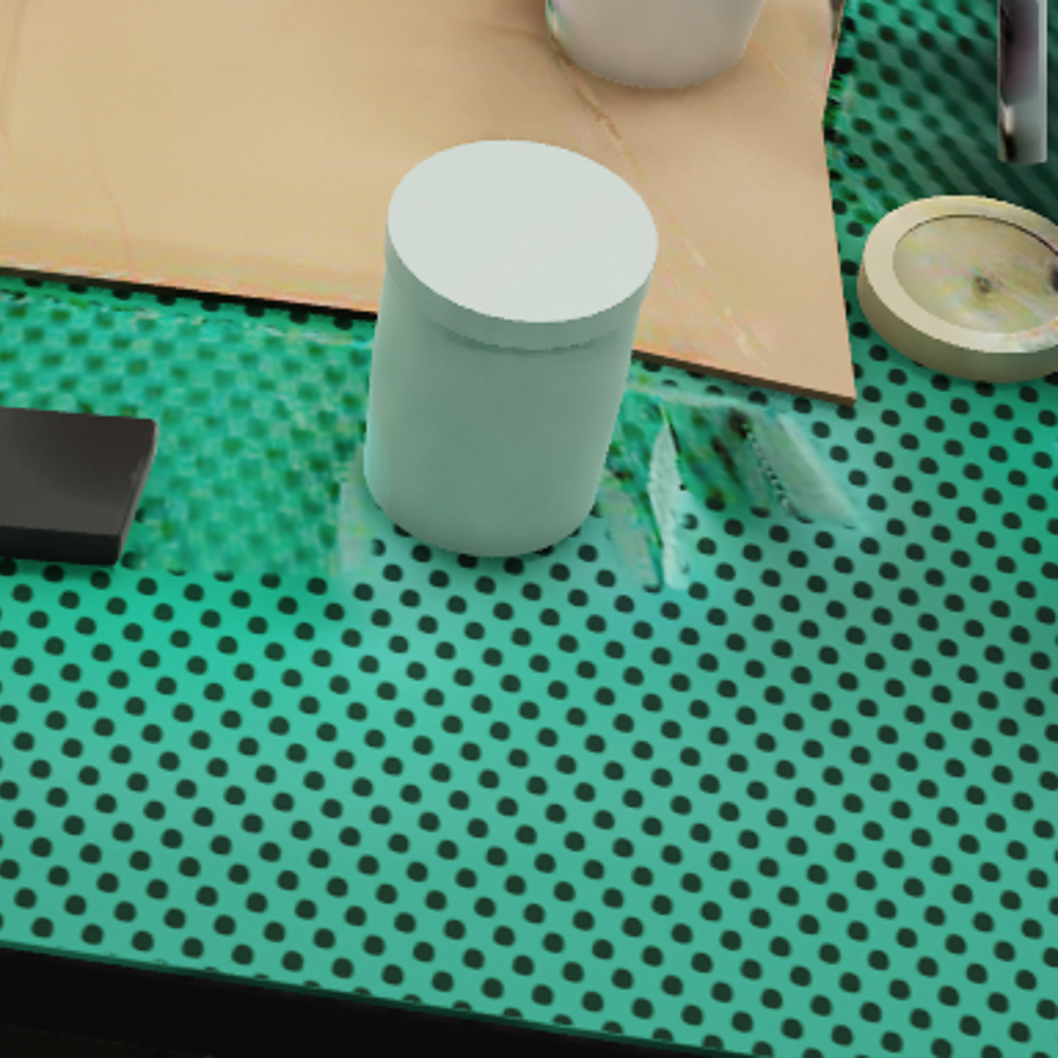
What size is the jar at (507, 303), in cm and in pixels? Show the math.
Actual span ≈ 16.3 cm
Edge pixels: (458, 553), (540, 143)
Apparent span = √((540 - 458)² + (553 - 143)²) = 418 px
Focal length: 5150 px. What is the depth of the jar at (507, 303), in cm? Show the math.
Depth = focal length × actual span / apparent span = 5150 × 16.3 / 418 = 200.8 cm
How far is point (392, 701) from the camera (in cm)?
195.9
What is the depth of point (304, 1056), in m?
1.88
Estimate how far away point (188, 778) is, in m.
1.92
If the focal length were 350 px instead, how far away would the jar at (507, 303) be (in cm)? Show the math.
Depth = focal length × actual span / apparent span = 350 × 16.3 / 418 = 13.6 cm
